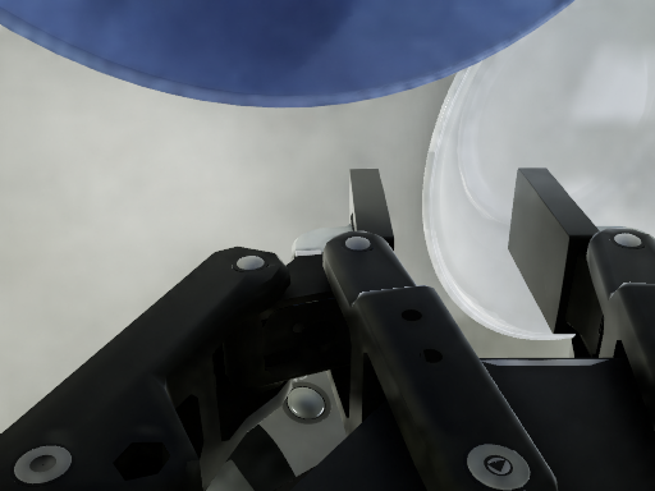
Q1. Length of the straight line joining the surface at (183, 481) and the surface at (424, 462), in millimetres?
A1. 25 millimetres.

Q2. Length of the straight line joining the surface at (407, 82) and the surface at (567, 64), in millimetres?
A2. 113 millimetres.

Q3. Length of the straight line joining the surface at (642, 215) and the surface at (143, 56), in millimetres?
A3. 198 millimetres.

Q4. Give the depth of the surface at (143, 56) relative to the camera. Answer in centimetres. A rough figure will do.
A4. 12 centimetres.

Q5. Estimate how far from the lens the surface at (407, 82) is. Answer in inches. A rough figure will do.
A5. 5 inches.

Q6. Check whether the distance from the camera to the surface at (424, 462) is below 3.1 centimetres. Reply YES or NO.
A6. NO.

